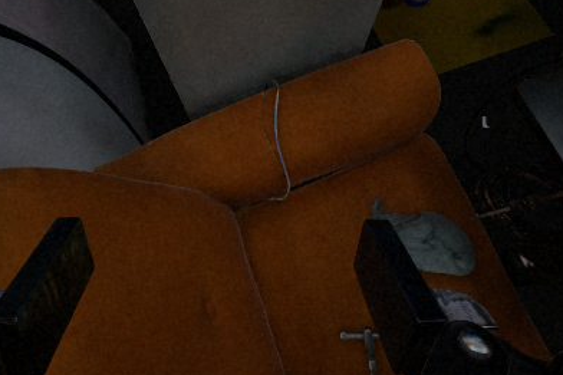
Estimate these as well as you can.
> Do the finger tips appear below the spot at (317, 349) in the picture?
no
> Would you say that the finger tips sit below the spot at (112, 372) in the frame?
no
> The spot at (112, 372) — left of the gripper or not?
yes
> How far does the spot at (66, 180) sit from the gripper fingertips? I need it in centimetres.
42.9 centimeters
